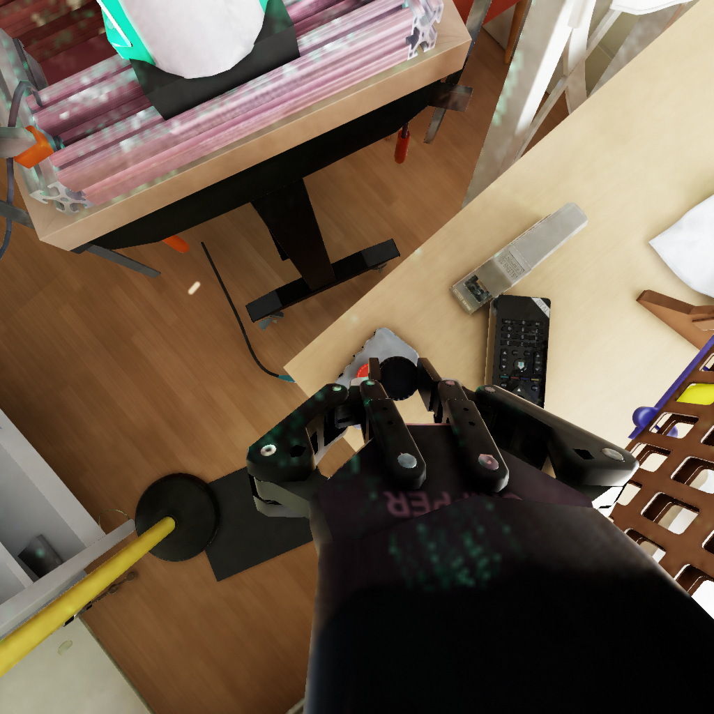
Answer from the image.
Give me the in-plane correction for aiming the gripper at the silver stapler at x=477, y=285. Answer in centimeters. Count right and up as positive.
+10.3, +4.8
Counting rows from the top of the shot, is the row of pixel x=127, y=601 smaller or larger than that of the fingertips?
larger
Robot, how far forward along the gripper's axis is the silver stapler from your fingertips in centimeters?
11.4
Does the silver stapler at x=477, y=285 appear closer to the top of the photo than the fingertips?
yes
